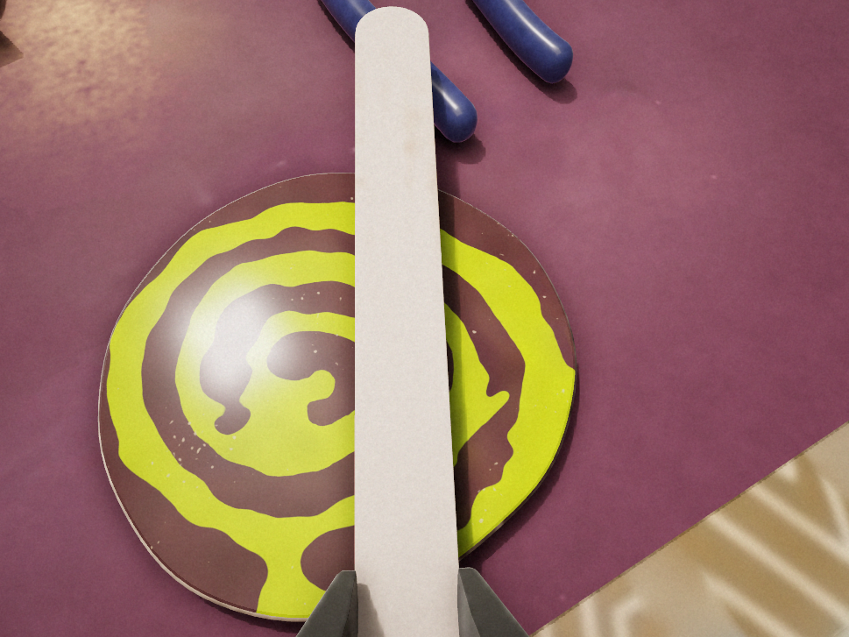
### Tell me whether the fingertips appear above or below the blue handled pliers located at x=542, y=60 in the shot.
below

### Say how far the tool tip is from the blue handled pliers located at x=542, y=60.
15.2 centimeters

